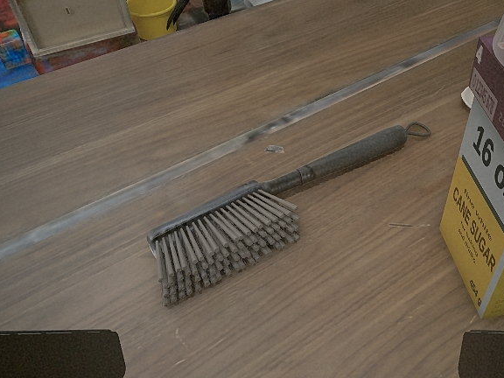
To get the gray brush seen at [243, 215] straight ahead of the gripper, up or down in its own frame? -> down
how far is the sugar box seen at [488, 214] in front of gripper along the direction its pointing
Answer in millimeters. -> about 236 mm
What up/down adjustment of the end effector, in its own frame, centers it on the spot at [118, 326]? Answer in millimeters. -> down by 200 mm
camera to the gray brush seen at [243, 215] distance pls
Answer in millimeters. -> about 463 mm
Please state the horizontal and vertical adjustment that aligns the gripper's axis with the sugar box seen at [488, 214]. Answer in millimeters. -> right by 129 mm / down by 102 mm
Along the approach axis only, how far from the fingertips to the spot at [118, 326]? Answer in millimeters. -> about 227 mm
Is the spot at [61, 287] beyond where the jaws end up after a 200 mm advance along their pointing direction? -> yes
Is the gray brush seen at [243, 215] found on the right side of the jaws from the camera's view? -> no
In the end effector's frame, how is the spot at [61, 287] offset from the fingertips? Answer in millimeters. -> left by 213 mm / down by 188 mm / forward by 262 mm
